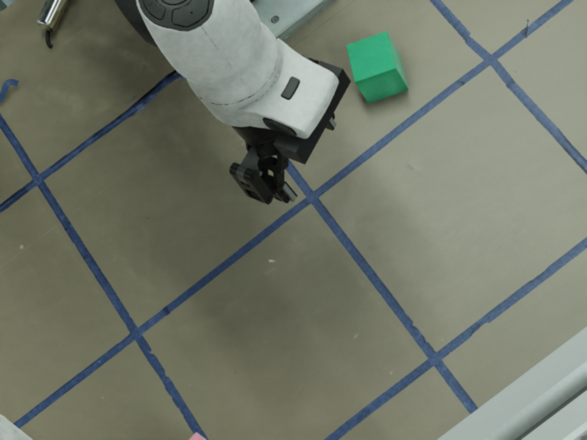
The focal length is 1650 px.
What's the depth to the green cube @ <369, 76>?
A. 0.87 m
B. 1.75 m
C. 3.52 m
B.
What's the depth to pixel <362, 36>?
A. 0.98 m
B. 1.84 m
B.
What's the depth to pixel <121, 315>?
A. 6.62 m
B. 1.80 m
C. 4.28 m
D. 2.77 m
B.
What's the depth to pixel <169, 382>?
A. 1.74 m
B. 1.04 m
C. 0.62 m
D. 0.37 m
A.
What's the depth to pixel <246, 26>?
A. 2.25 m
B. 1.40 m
B.
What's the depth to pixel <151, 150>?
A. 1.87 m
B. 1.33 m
A.
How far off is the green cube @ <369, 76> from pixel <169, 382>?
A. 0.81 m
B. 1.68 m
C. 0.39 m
C.
